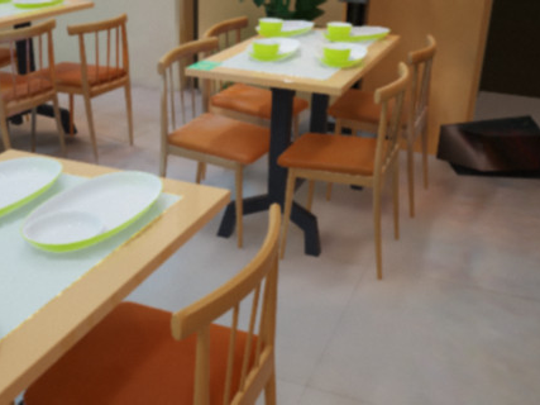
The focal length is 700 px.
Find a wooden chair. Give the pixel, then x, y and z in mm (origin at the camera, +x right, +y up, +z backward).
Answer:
(371,166), at (374, 133, -2589)

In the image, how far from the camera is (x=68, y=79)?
11.691ft

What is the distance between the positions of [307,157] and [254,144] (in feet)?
0.953

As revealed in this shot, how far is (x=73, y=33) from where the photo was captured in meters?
3.400

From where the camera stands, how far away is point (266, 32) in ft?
10.367

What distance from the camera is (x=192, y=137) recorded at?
2863 mm

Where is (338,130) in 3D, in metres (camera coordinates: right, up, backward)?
(0.317, 0.332, -3.252)

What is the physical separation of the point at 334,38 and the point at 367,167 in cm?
82.4

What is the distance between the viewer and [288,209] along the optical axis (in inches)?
108.03

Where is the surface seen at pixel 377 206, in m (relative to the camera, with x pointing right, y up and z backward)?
(0.400, -0.016, -2.609)

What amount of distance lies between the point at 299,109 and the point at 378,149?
0.999m

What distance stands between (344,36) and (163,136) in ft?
3.119

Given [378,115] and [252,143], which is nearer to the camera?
[252,143]

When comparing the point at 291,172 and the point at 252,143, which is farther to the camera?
the point at 252,143

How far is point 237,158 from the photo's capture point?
2.752 metres

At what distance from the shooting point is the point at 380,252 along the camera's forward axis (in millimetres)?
2679

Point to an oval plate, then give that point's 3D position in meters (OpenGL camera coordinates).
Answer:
[297,24], at (0.137, 0.877, -3.453)

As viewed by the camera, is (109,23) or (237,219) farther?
(109,23)

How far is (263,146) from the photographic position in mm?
2870
